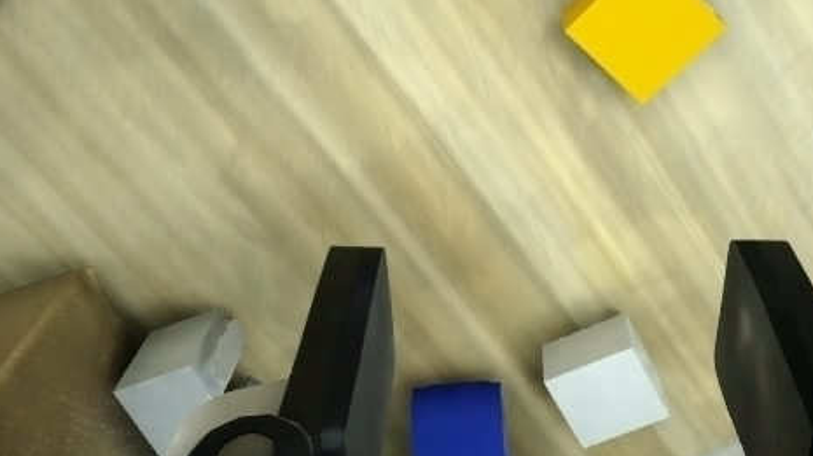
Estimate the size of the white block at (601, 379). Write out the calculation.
Physical size ≈ 3.7 cm
Opposite edges: (582, 330), (623, 432)
Size in the image = sqrt((623 - 582)^2 + (432 - 330)^2) = 110 px
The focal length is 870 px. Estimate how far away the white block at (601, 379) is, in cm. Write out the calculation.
Depth = focal length * physical size / size in the image = 870 * 3.7 / 110 = 29.3 cm
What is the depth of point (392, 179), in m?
0.29
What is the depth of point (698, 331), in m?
0.31
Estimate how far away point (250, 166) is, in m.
0.29
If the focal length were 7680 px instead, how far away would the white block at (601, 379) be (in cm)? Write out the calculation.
Depth = focal length * physical size / size in the image = 7680 * 3.7 / 110 = 258.3 cm
